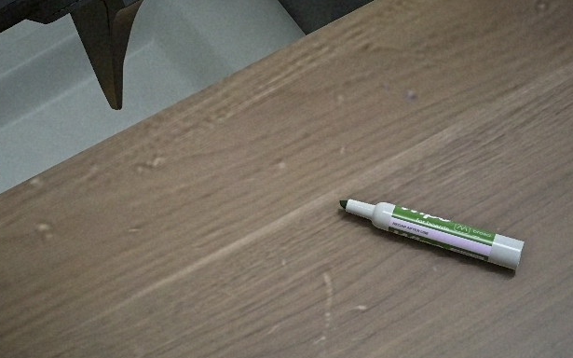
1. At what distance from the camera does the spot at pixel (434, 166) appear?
Around 1.70 metres.
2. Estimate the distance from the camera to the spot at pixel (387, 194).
It's 1.69 metres away.
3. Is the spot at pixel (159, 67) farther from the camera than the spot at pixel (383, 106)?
yes
